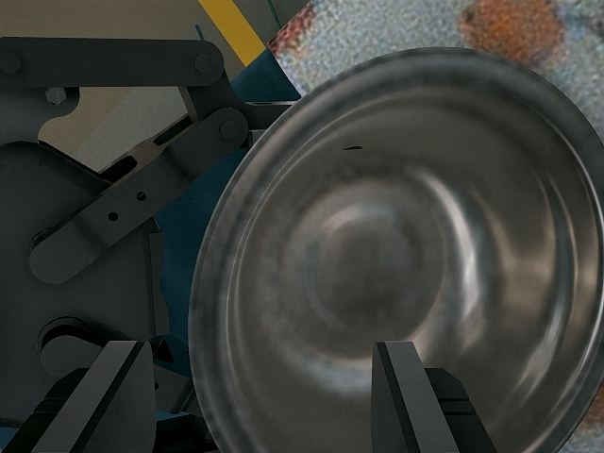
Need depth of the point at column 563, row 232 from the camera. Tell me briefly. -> Depth: 7.8 inches.
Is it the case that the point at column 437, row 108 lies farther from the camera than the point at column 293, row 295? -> Nope.
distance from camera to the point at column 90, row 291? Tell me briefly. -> Roughly 7.1 inches from the viewpoint.
